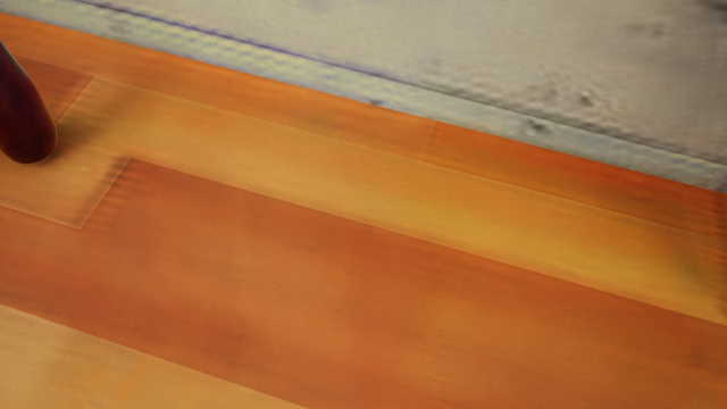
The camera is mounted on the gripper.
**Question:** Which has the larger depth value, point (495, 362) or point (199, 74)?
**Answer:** point (199, 74)

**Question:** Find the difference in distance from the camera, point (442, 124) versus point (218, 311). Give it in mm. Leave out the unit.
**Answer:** 44

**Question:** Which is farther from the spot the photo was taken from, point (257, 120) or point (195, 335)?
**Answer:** point (257, 120)

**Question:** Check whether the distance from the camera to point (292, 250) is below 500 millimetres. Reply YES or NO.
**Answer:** YES

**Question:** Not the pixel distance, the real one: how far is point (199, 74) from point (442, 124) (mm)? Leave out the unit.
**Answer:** 89

